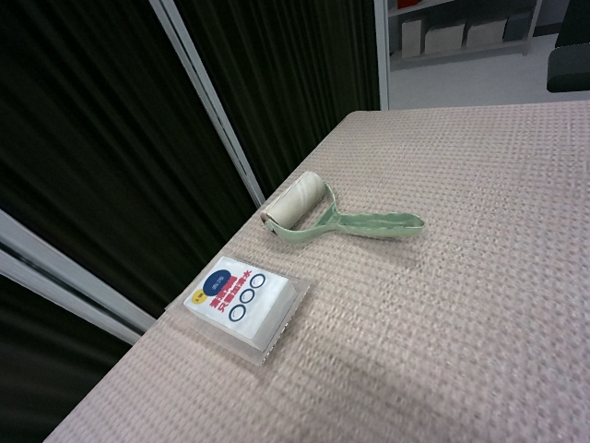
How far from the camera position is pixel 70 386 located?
1.573 ft

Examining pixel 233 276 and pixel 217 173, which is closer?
pixel 233 276

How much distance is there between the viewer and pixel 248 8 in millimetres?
587

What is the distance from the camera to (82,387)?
19.61 inches

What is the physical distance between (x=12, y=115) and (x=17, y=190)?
11.5cm

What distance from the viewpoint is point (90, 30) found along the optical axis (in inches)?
17.03

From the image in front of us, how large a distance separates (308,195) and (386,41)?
31.25 inches

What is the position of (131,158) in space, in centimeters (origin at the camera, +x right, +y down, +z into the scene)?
(-33.9, -13.1, 52.2)

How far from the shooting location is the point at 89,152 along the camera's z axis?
0.468 m

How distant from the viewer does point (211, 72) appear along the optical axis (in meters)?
0.595

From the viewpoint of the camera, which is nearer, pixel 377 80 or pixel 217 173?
pixel 217 173

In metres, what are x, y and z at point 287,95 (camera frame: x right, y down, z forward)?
(-0.023, -0.367, 0.733)

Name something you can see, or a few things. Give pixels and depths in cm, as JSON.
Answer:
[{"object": "lint roller", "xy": [313, 185], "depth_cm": 36.3}, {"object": "white sponge pack", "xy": [254, 310], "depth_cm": 24.9}]

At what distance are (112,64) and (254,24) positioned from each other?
13.18 inches

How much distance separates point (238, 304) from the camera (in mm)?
259

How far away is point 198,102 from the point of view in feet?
1.990

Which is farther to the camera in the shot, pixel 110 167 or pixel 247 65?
pixel 247 65

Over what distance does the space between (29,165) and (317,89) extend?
0.704 m
